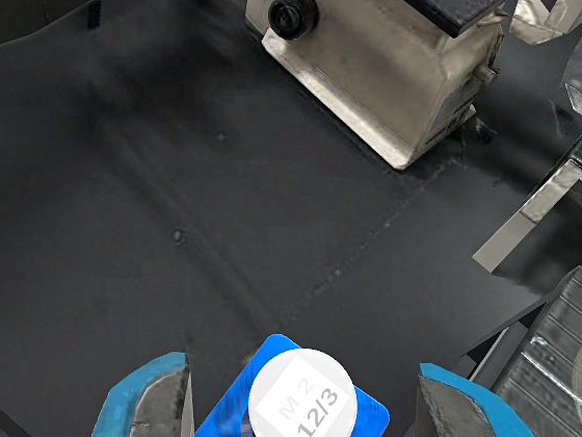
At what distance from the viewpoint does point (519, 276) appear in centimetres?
46.0

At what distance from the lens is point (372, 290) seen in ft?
1.41

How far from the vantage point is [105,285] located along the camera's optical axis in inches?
15.59

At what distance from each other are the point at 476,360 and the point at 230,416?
24.9cm

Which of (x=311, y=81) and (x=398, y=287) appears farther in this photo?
(x=311, y=81)

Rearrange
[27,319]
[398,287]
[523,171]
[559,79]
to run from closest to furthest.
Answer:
[27,319], [398,287], [523,171], [559,79]

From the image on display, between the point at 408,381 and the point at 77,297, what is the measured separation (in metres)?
0.27

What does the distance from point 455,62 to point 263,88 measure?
8.03 inches

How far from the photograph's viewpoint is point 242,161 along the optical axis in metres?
0.48

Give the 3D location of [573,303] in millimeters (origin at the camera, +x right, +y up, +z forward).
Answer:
(157, -47, 269)

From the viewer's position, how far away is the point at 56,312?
37.9 centimetres

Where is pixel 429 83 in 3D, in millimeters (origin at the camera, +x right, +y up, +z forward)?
(124, 121, 442)

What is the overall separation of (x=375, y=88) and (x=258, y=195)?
0.16m

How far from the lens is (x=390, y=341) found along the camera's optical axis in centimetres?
40.6

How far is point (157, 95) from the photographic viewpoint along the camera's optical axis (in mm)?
508

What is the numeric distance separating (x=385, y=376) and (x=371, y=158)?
0.22 m

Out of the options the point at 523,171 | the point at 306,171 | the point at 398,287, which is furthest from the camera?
the point at 523,171

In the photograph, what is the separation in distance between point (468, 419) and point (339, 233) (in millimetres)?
341

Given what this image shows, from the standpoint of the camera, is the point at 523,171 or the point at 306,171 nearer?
the point at 306,171

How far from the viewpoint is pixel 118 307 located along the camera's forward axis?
388mm

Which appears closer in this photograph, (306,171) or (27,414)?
(27,414)

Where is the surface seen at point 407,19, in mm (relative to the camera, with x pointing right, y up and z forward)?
(100, 170, 424)

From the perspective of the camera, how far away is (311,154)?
0.50 metres
